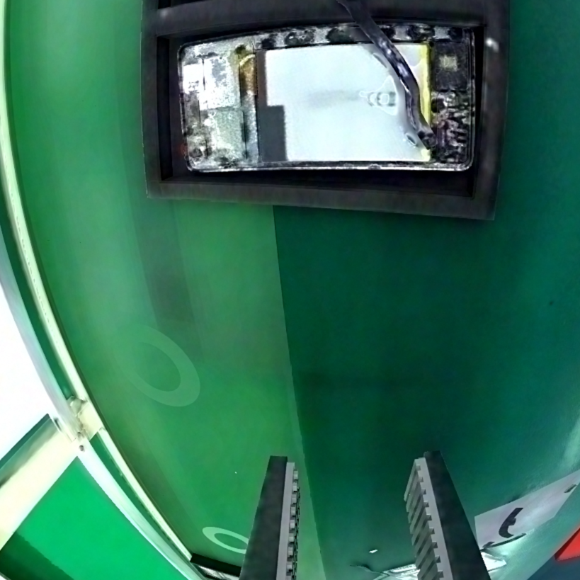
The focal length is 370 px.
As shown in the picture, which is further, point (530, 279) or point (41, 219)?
point (41, 219)

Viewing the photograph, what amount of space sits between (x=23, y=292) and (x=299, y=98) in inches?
13.72

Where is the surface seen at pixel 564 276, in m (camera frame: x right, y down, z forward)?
(0.170, -0.002, 0.189)

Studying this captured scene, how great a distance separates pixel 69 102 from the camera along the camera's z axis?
0.761 feet

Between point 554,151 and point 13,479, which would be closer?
point 554,151

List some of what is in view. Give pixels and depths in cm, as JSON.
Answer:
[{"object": "opened phone", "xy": [273, 114], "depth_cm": 17.6}, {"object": "translucent flat bag", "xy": [532, 510], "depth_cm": 30.4}]

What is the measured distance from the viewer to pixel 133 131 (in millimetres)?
229

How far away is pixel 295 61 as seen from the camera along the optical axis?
160mm

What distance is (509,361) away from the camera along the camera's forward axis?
227 mm

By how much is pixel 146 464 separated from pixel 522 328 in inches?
18.22

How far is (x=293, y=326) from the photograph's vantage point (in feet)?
0.840

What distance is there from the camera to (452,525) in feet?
0.243

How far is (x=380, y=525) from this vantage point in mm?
367

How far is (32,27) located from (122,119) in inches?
5.61

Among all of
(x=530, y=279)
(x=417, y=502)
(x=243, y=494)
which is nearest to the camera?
(x=417, y=502)

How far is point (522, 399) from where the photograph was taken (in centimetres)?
24.0

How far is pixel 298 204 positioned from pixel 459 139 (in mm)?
89

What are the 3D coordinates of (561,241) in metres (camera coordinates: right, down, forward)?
(0.161, -0.024, 0.180)
